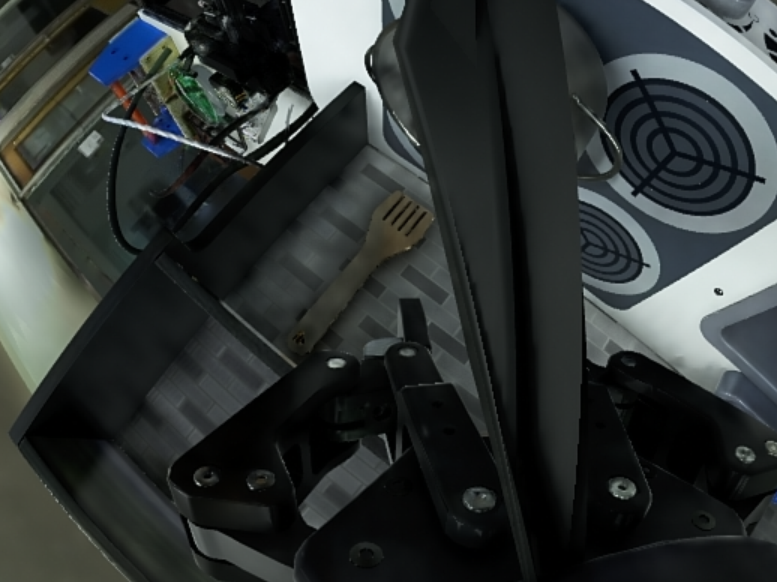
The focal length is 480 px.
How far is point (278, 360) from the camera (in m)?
0.264
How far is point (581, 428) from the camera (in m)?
0.038
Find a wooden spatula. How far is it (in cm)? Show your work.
Location: (380, 228)
Opposite edges: (288, 335), (418, 203)
Size in pixels = √((418 - 288)² + (335 - 203)²) = 185 px
True size ≈ 15.7 cm
Depth = focal length × true size / size in pixels = 480 × 15.7 / 185 = 40.7 cm
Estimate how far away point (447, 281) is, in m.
0.409
